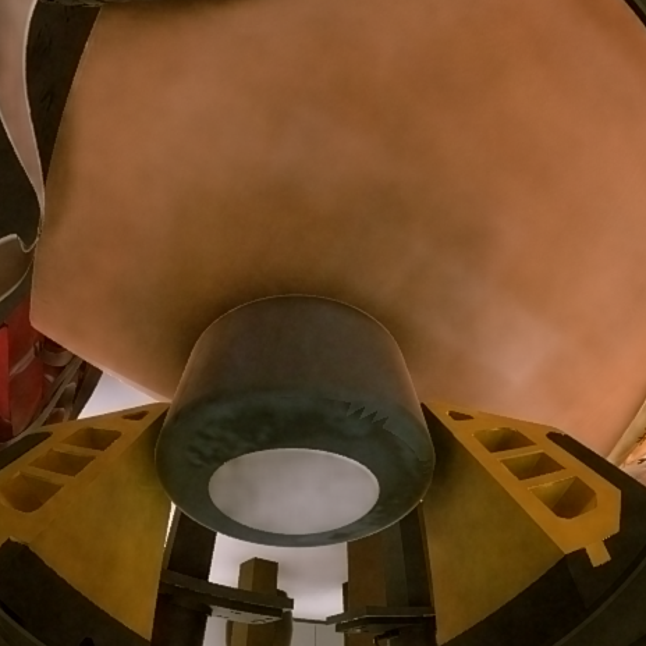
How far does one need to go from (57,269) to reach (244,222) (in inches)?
2.30

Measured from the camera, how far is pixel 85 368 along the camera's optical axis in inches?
15.48

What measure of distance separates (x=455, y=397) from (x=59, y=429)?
115 mm

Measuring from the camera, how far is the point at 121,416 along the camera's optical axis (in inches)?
3.05

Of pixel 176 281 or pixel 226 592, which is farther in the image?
pixel 226 592

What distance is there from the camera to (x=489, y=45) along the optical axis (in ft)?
0.20

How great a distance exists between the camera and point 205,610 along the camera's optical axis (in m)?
0.26

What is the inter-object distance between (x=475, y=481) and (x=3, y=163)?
15.5cm

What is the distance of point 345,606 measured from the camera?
1.40m

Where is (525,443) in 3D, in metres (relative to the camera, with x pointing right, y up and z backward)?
(0.044, -0.026, -0.069)

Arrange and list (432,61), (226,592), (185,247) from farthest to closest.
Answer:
(226,592)
(185,247)
(432,61)

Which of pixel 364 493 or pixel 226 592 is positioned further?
pixel 226 592

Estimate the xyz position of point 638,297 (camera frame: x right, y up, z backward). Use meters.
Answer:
(0.113, 0.007, -0.099)

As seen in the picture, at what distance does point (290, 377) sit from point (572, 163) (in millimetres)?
87

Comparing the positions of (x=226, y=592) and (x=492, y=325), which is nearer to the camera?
(x=492, y=325)

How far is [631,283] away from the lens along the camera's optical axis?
9.6cm

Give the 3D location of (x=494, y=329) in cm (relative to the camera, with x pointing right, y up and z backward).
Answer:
(5.1, -0.2, -10.3)

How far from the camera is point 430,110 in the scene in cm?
6.9

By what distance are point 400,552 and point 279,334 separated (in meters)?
0.50

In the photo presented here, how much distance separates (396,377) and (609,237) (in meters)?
0.08

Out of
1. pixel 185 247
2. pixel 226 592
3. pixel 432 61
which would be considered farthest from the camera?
pixel 226 592

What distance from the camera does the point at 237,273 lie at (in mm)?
90

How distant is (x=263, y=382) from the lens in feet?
0.21
